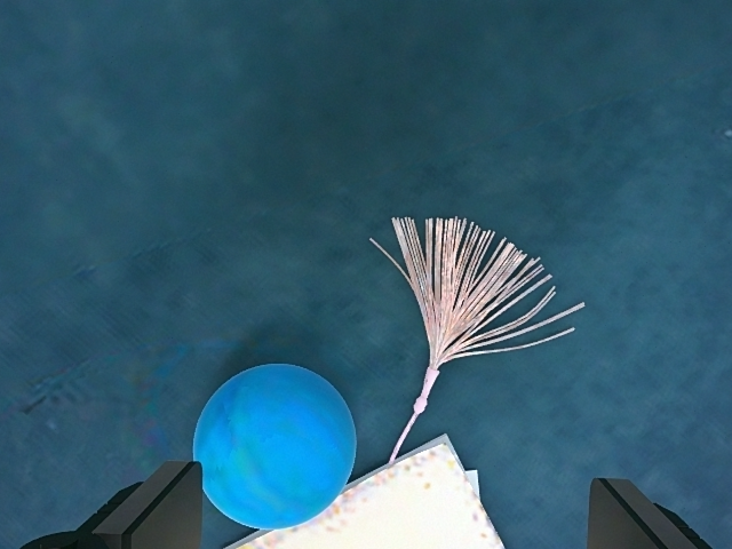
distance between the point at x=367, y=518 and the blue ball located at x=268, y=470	76 millimetres
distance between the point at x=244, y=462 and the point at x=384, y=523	87 millimetres
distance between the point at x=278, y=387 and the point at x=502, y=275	109 millimetres
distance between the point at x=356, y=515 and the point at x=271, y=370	83 millimetres
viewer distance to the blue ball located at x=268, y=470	216 millimetres
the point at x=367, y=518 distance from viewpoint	272 millimetres
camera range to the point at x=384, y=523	272 millimetres
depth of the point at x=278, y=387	230 millimetres
